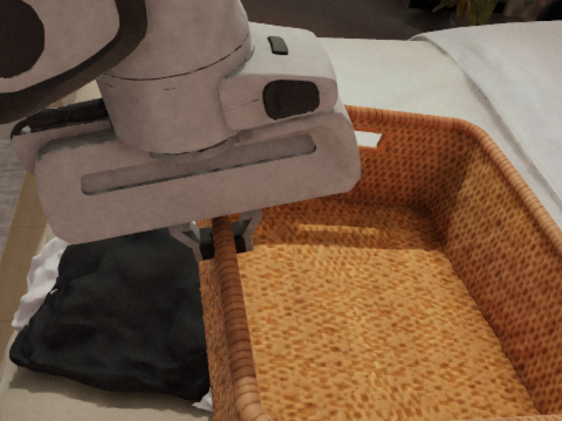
Pick the farther one: pixel (399, 92) or pixel (283, 310).

Pixel (399, 92).

Estimate the camera's range to pixel (49, 254).

About 88 cm.

What's the distance to pixel (368, 88) from the camera position?

About 124 cm.

Give me the range from the camera to pixel (362, 347).

About 51 cm.

depth from camera for pixel (508, 318)

About 54 cm.

